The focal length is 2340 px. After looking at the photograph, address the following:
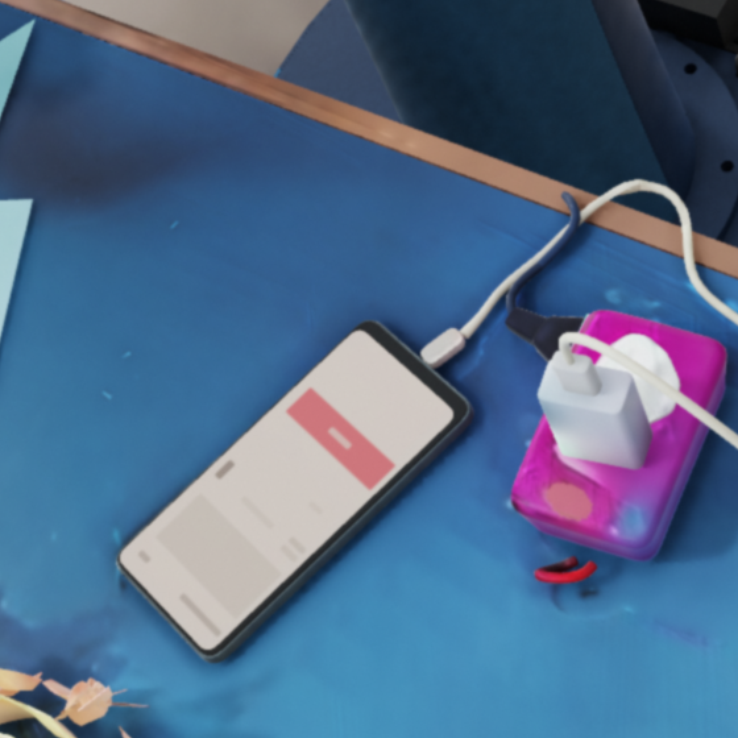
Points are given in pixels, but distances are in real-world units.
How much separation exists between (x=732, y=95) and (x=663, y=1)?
3.19 inches

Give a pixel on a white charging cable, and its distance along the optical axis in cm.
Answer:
(729, 436), 85.8 cm

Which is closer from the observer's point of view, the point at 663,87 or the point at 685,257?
the point at 685,257

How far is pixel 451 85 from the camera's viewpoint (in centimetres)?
139.7

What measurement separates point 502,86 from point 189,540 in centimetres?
46.4

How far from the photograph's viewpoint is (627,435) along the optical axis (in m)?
0.93

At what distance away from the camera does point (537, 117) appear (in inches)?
56.16

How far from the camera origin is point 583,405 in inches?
36.08

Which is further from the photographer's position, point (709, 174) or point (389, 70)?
point (709, 174)

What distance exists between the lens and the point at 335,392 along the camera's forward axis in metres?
1.05

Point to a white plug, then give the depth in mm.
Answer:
[571,381], 910 mm

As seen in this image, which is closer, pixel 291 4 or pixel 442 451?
pixel 442 451

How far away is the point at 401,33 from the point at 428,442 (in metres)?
0.41

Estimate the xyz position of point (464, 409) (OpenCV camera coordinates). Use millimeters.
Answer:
(42, 18, 1023)

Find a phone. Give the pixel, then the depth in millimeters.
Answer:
[307, 476], 1031 millimeters

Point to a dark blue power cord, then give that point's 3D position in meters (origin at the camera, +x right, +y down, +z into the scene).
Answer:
[556, 251], at (0.084, -0.053, 1.049)

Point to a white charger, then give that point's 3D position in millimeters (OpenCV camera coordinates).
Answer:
(581,418), at (84, 20, 926)

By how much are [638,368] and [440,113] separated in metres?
0.60

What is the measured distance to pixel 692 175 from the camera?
62.56 inches

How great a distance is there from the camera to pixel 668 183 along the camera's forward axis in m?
1.55

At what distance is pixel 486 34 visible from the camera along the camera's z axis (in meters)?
1.35

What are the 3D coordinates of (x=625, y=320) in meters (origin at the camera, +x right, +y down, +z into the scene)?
(0.108, -0.020, 0.987)
